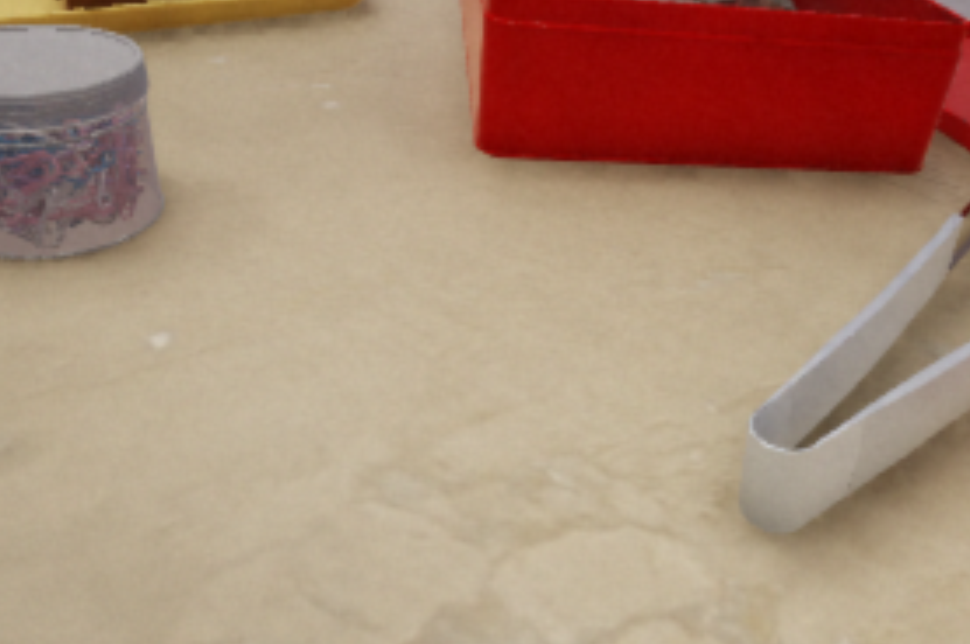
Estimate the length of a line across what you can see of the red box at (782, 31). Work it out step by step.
Real span ≈ 20.0 cm
Opposite edges: (462, 19), (962, 39)
Span in the image = sqrt((962 - 462)^2 + (39 - 19)^2) = 500 px
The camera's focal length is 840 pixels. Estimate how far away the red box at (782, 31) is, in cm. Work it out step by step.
Depth = focal length * real span / span in the image = 840 * 20.0 / 500 = 33.6 cm
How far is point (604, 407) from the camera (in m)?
0.215
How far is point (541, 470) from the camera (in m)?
0.194
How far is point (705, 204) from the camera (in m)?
0.319
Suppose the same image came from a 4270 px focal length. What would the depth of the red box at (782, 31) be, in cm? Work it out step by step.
Depth = focal length * real span / span in the image = 4270 * 20.0 / 500 = 170.8 cm
